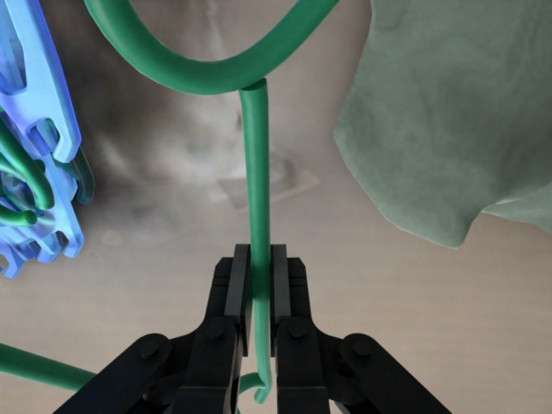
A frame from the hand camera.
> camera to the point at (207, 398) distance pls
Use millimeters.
approximately 90 mm
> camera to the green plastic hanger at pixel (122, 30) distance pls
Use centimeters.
approximately 6.9 cm
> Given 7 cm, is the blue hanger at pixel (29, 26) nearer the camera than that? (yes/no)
no
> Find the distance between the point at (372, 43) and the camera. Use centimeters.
approximately 18.1 cm
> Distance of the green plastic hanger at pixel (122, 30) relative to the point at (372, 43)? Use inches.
approximately 5.6 in
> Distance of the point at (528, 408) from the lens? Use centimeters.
approximately 46.0 cm
